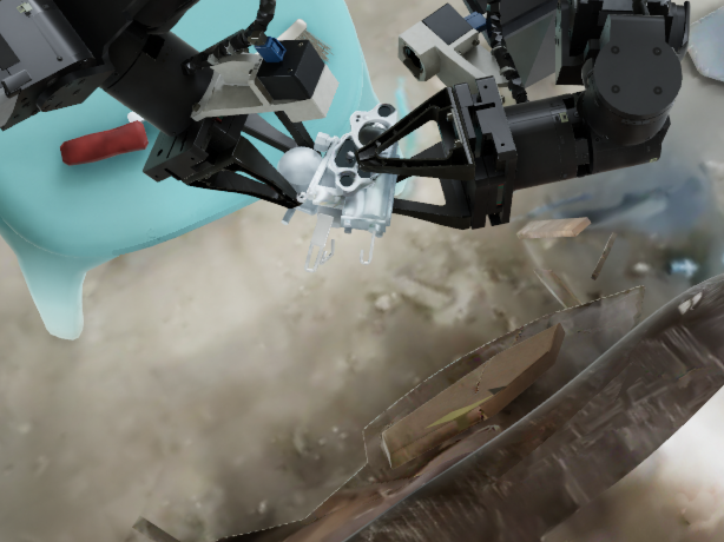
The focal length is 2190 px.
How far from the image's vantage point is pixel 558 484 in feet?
5.424

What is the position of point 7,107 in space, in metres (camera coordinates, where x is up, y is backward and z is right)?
(0.098, -1.309, -0.212)

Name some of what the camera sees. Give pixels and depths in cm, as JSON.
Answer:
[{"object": "brush", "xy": [107, 146], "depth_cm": 166.5}, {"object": "silver carburetor", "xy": [341, 198], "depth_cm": 144.3}]

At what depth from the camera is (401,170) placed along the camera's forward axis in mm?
1436

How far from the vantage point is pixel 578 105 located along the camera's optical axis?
144.8 cm

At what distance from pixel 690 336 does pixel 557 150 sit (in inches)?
10.61

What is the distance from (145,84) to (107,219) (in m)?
0.292

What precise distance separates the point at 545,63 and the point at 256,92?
68.1cm

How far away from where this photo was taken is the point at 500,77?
150.0 cm

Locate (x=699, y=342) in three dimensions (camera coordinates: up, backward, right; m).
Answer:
(-0.054, -1.656, 0.256)

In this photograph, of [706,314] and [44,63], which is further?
[706,314]

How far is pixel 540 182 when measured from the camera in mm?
1470

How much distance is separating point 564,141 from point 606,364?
0.977 ft

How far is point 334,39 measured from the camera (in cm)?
169.6

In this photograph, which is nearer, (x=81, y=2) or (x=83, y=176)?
(x=81, y=2)

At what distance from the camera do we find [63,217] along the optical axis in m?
1.674

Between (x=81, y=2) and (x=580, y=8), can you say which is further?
(x=580, y=8)

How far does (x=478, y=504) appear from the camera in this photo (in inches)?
65.31
